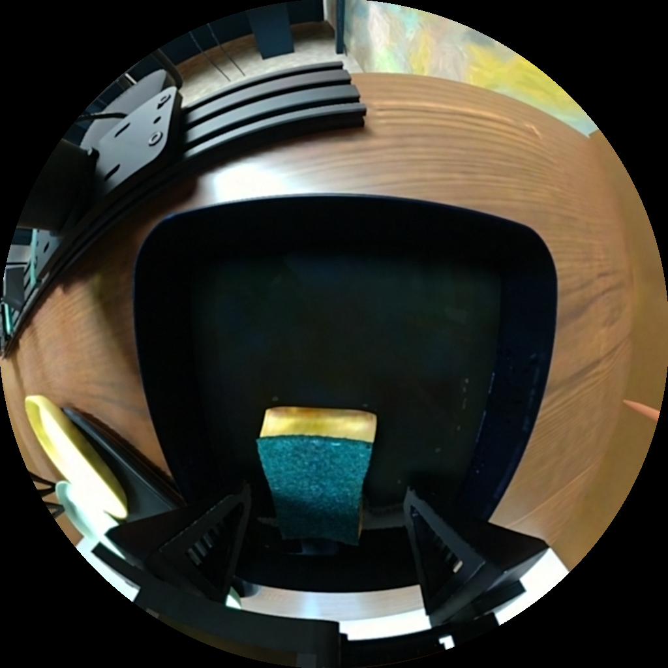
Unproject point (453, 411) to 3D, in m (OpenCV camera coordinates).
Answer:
(0.069, 0.045, 0.116)

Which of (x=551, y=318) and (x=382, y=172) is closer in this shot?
(x=551, y=318)

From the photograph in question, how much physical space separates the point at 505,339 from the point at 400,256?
2.89 inches

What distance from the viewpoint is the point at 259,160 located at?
10.2 centimetres

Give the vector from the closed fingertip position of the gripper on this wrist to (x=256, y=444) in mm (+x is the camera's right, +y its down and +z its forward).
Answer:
(-42, -19, 20)

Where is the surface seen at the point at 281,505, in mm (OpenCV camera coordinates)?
(-29, 95, 101)

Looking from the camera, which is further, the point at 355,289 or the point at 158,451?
the point at 158,451

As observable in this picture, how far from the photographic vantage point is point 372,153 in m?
0.101

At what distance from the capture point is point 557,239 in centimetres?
10.5

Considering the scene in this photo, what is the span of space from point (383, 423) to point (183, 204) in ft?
0.572

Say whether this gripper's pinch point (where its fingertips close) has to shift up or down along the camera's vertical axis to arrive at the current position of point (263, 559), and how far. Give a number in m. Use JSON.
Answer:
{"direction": "down", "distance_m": 0.120}

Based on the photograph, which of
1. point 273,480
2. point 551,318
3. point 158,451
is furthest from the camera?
point 158,451

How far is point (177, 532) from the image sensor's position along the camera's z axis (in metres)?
0.041

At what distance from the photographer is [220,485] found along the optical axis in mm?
121

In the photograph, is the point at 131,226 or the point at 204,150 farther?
the point at 131,226

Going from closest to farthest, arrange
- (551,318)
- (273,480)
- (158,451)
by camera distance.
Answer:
(551,318) → (273,480) → (158,451)

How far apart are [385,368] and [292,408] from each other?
0.167 ft

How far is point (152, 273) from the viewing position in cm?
7.7

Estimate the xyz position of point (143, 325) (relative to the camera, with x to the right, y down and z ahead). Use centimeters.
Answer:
(-8.1, -0.4, 7.5)

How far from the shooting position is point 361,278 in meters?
0.105

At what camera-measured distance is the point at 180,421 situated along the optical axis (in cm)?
9.5

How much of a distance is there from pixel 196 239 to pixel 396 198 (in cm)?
8.6

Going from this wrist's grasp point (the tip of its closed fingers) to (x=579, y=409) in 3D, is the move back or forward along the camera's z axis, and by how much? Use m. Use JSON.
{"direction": "forward", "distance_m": 0.028}

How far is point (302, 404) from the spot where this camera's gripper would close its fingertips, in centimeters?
5.1

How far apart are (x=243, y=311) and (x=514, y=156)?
21.4 centimetres

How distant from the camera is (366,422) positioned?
10.5 centimetres

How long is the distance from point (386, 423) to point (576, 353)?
18.1 centimetres
